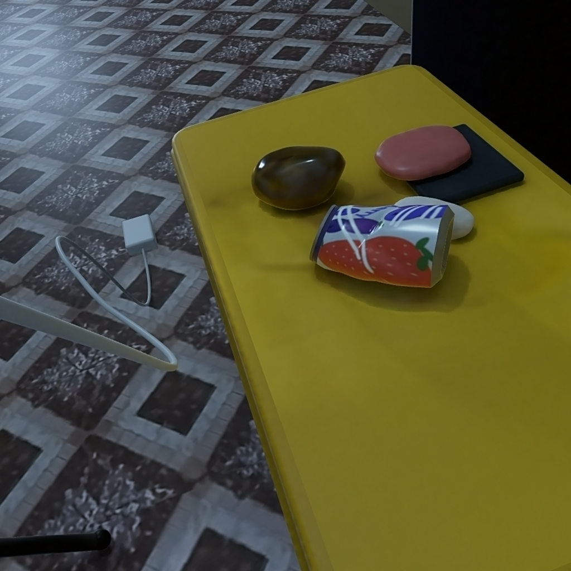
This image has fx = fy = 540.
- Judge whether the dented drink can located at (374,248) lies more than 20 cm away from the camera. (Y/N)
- Y
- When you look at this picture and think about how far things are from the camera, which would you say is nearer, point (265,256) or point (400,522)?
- That's point (400,522).
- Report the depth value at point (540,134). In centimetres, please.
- The camera is 70.6 cm from point (540,134).
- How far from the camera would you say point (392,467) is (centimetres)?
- Estimated at 36.3 cm.
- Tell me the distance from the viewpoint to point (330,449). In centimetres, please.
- 37.8 cm, roughly.
